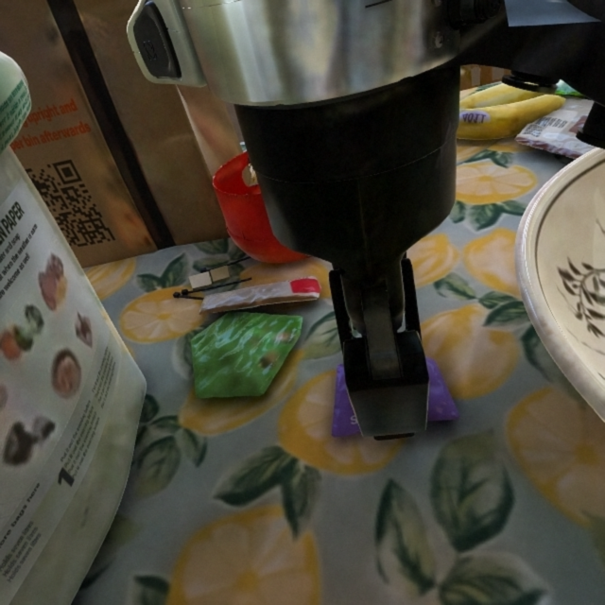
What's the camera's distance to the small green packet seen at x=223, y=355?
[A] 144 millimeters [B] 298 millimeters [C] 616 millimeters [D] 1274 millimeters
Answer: B
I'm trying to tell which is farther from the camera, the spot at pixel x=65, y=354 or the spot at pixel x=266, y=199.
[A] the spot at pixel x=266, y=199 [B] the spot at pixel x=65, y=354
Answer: B
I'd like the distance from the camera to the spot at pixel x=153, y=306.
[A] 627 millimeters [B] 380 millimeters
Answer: B
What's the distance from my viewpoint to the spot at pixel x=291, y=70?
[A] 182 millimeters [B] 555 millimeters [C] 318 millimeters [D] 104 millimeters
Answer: D
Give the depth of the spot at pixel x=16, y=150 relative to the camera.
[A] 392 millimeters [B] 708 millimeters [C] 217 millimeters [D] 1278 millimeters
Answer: A
